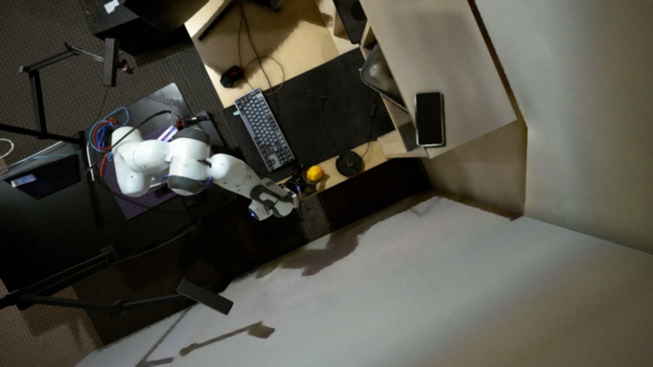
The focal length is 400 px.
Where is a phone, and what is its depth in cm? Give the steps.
Pixel: (431, 104)
Edges: (427, 91), (430, 145)
Apparent span = sqrt((430 - 427)^2 + (145 - 91)^2) = 54 px
True span: about 14.2 cm
Depth = focal length * true span / apparent span = 400 * 14.2 / 54 = 105.2 cm
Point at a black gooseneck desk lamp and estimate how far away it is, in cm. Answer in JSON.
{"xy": [344, 160], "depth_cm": 180.7}
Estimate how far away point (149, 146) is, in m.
1.227
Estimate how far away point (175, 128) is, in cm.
180.3
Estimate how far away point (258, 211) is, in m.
1.606
